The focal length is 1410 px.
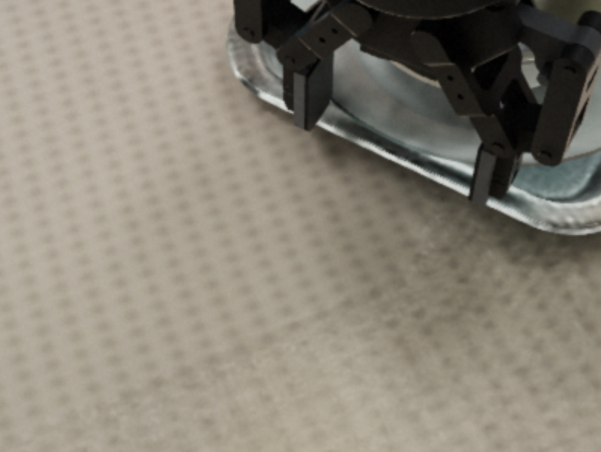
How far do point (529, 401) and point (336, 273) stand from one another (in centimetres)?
9.3

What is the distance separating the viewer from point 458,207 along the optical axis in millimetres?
587

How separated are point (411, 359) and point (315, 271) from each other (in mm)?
54

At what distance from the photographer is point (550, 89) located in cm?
48.1

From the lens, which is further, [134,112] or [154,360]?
[134,112]

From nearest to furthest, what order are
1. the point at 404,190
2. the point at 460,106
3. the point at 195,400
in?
1. the point at 460,106
2. the point at 195,400
3. the point at 404,190

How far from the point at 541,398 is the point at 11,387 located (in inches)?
7.98

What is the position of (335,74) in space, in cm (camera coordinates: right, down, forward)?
(1.5, -6.5, 60.0)

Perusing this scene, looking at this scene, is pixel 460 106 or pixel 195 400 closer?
pixel 460 106

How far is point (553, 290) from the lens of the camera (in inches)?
22.27

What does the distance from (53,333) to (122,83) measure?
12.8 cm

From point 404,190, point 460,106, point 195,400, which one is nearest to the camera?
point 460,106

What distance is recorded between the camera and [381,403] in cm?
53.7

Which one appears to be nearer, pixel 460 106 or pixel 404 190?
pixel 460 106

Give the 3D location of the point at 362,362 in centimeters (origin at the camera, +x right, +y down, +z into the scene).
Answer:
(2.4, 5.3, 54.6)

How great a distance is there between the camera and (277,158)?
0.60 metres

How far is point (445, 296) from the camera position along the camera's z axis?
0.56 metres

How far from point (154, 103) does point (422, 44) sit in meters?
0.17

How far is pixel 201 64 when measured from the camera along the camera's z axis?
629 mm

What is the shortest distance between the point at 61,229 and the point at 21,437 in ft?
0.31

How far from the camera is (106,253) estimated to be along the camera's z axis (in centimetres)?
57.3

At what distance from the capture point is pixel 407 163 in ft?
1.89

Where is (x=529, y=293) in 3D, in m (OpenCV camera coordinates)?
(0.092, 0.027, 0.565)
